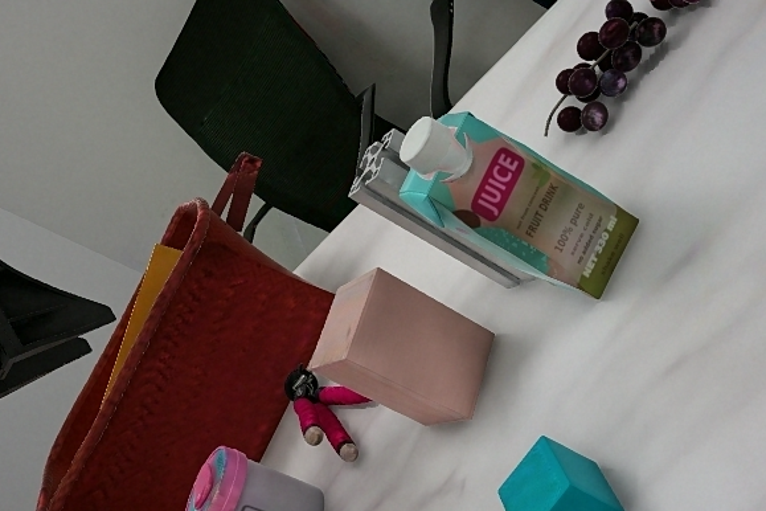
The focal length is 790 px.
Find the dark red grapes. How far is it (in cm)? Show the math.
Position in the image: (615, 61)
Edge pixels: (561, 128), (640, 12)
Size in pixels = sqrt((640 - 561)**2 + (128 - 12)**2) = 140 px
Real size ~ 9.3 cm
Distance = focal length * real size / size in pixels = 790 * 9.3 / 140 = 52.5 cm
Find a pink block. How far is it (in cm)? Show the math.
Position in the image: (421, 339)
Edge pixels: (329, 311), (481, 384)
Size in pixels = sqrt((481 - 329)**2 + (384 - 311)**2) = 169 px
Real size ~ 11.3 cm
Distance = focal length * real size / size in pixels = 790 * 11.3 / 169 = 52.8 cm
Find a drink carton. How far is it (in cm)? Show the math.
Position in the image: (531, 223)
Edge pixels: (493, 255), (545, 159)
Size in pixels = sqrt((545 - 493)**2 + (255 - 159)**2) = 109 px
Real size ~ 6.6 cm
Distance = focal length * real size / size in pixels = 790 * 6.6 / 109 = 47.8 cm
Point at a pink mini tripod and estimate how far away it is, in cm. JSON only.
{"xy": [308, 391], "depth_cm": 74.1}
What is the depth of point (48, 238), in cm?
220.8
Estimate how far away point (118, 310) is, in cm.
223.2
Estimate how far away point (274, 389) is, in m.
0.833
